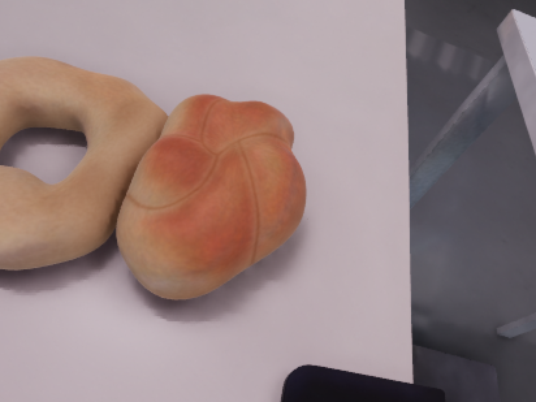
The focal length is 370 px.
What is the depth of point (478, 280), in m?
1.18
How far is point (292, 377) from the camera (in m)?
0.14
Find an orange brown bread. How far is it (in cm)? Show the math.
Position in the image: (242, 197)
Opposite edges: (155, 294), (274, 107)
Size in pixels = √((274 - 155)² + (294 - 107)²) = 222 px
True size ≈ 9.3 cm
Distance = focal length × true size / size in pixels = 370 × 9.3 / 222 = 15.5 cm
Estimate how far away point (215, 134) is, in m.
0.15
